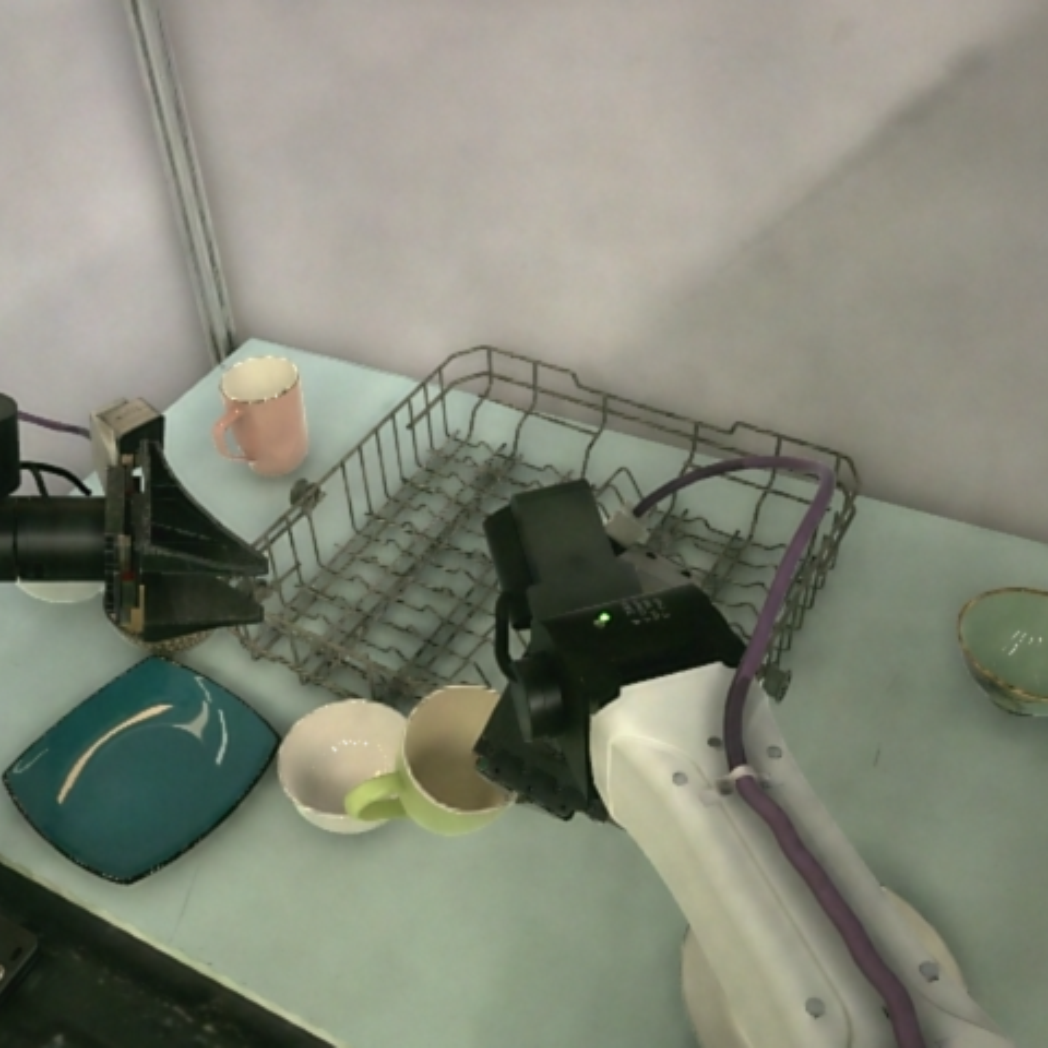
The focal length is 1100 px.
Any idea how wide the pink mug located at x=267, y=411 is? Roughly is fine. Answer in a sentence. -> My estimate is 9 centimeters.
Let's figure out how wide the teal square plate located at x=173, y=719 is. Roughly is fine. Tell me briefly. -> 19 centimeters, roughly.
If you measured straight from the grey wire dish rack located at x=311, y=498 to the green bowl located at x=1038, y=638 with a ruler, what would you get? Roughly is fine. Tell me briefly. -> roughly 65 centimeters
